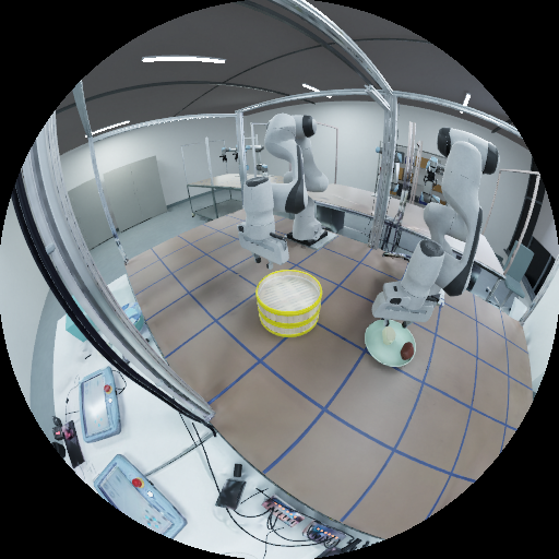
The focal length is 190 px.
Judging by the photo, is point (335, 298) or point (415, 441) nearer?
point (415, 441)

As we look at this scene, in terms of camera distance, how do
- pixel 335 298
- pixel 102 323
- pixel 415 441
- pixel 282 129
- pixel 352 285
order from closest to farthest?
pixel 102 323 < pixel 415 441 < pixel 282 129 < pixel 335 298 < pixel 352 285

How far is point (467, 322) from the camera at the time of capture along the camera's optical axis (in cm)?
58.4

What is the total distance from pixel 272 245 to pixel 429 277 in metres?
0.44

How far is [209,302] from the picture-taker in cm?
77.2

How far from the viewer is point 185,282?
88.7 centimetres

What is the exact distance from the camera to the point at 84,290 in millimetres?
131

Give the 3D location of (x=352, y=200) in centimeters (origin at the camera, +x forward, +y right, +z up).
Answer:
(197.7, 82.7, 90.2)

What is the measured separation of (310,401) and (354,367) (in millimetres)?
174

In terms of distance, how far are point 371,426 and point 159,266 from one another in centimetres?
124.9

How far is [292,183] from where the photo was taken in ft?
1.80

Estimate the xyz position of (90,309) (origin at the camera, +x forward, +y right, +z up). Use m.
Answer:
(0.135, -0.203, -0.032)

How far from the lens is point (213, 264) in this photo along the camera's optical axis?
1.00 m

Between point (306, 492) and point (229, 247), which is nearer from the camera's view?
point (306, 492)

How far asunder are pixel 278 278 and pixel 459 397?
81.2cm

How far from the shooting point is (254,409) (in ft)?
1.44

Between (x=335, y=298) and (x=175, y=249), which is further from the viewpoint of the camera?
(x=175, y=249)

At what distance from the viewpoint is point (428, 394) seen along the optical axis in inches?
15.88

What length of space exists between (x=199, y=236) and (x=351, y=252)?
1038 mm

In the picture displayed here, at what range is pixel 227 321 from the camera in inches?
27.30

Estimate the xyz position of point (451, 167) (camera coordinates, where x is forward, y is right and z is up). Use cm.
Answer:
(28.8, 42.9, 27.9)

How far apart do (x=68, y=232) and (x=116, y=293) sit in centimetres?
123.4

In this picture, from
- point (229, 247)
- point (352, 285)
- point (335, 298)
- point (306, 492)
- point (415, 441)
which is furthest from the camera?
point (229, 247)
